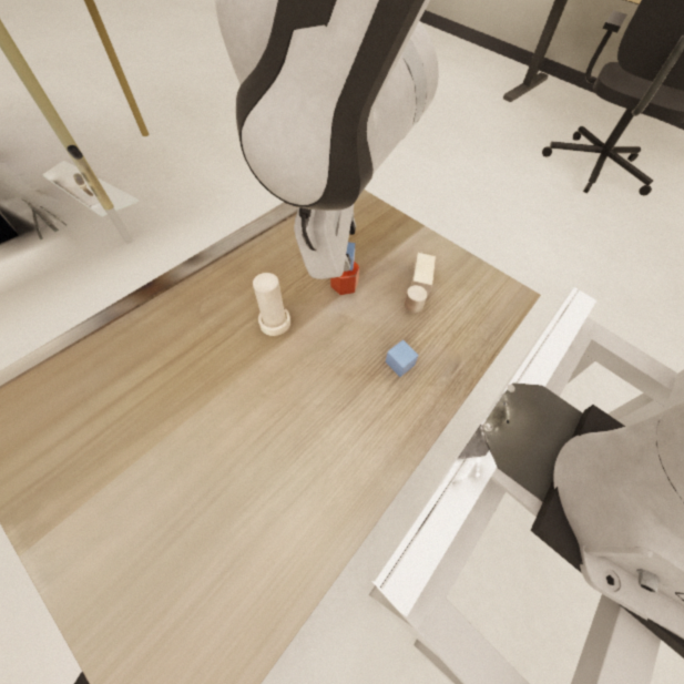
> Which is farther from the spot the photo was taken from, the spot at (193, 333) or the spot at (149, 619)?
the spot at (193, 333)
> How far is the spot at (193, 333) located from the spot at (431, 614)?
0.419 meters
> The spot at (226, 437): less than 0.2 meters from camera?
no
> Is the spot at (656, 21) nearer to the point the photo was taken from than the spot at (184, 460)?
no
